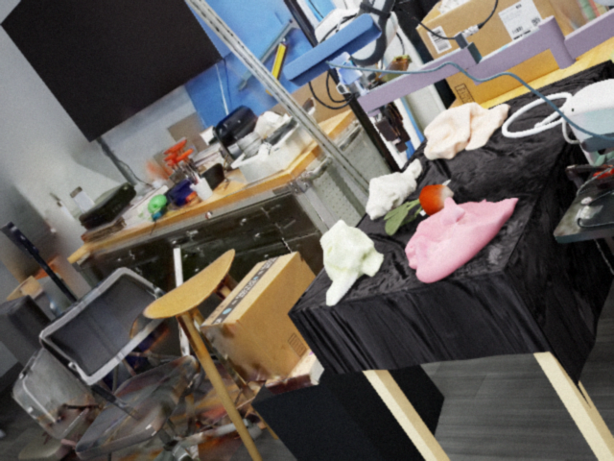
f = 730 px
Prompt: What's the distance between the peach cloth at x=451, y=134 and the pink cloth at x=444, y=241 (cm)?
Response: 64

Prompt: Of the peach cloth at x=451, y=134 and the chair at x=116, y=333, which lies nearer to the camera?
Response: peach cloth

Prompt: Is the pink cloth at x=444, y=241 less than 67 centimetres out from the lens? Return a boolean.
Response: false

Prompt: Need depth of the stool at x=187, y=295 from the camera. In cm, please.
Response: 283

Prompt: distance from the point at x=435, y=153 to the long grey rail at x=316, y=133 (cm)?
Response: 76

Prompt: what depth is the point at x=435, y=153 at
In cm, please.
Response: 205

Prompt: Given 570 centimetres, is the long grey rail at x=316, y=133 nearer the camera than that? Return a boolean.
Response: true

Prompt: Estimate how far from the lens the point at x=429, y=227 is. In cm, please.
Response: 163

